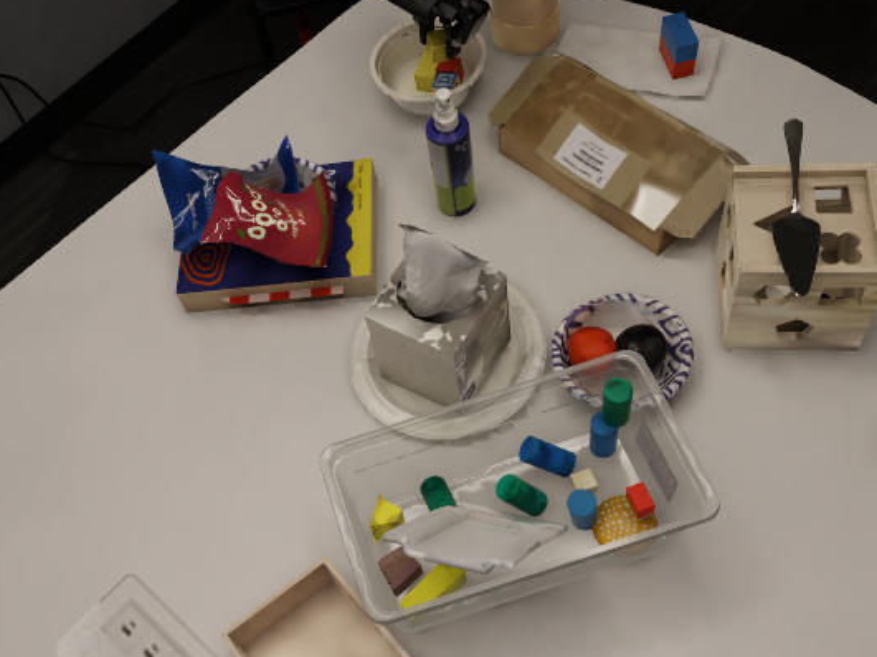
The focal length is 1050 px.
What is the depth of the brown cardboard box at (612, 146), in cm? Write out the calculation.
True size ≈ 14.0 cm
Edge pixels: (577, 202), (643, 100)
Apparent size = √((643 − 577)² + (202 − 100)²) = 121 px
Depth = focal length × true size / apparent size = 1050 × 14.0 / 121 = 121.5 cm
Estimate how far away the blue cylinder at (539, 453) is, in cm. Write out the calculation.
True size ≈ 6.1 cm
Edge pixels: (520, 446), (574, 467)
Apparent size = √((574 − 520)² + (467 − 446)²) = 58 px
Depth = focal length × true size / apparent size = 1050 × 6.1 / 58 = 110.4 cm
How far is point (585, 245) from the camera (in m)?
1.270
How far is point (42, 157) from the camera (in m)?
2.626
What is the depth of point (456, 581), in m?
1.062
